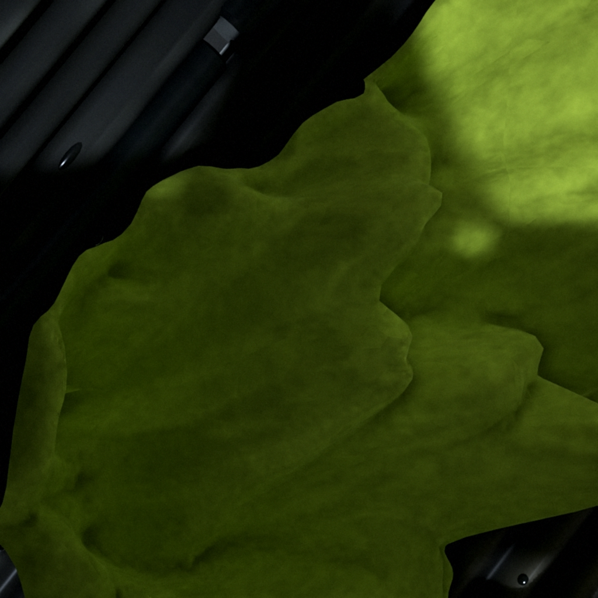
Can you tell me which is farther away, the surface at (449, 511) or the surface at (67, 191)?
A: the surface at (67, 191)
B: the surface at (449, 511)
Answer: A: the surface at (67, 191)
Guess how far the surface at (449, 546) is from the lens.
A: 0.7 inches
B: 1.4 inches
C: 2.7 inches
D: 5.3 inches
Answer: D: 5.3 inches
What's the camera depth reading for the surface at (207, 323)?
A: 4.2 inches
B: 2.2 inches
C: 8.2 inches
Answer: A: 4.2 inches
